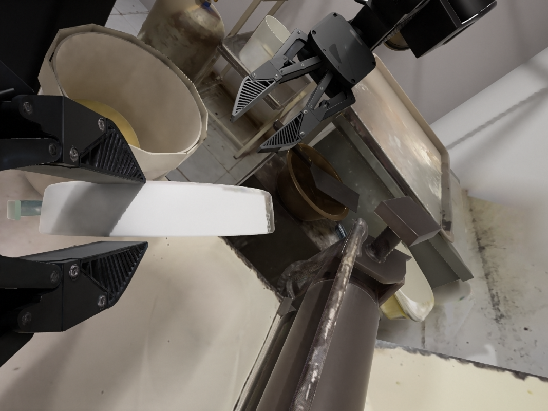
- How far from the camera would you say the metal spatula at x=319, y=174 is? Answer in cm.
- Roughly 73.7 centimetres from the viewpoint.
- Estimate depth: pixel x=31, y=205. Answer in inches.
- 9.3 inches.
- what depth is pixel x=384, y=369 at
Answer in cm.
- The camera is 45.6 centimetres from pixel x=384, y=369.
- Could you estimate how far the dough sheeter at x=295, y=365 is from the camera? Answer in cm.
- Estimated at 31.0 centimetres.
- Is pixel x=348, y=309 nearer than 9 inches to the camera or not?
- no
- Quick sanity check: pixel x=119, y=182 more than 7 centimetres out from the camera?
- yes
